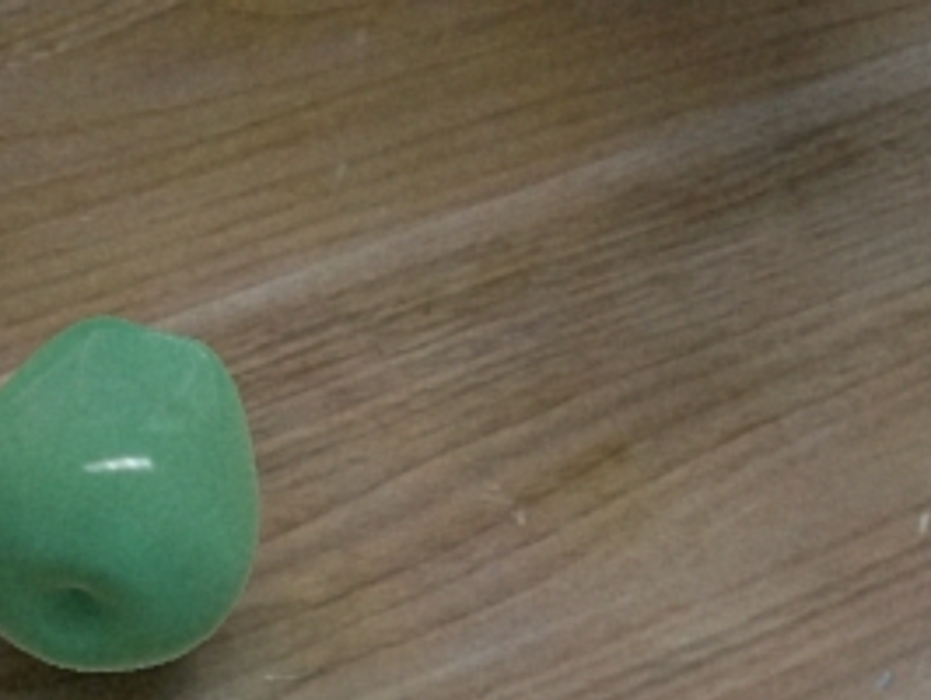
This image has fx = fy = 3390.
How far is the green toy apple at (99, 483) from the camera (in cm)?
74.3
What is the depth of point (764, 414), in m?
0.80
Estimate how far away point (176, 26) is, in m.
0.83
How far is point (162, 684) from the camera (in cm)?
76.5
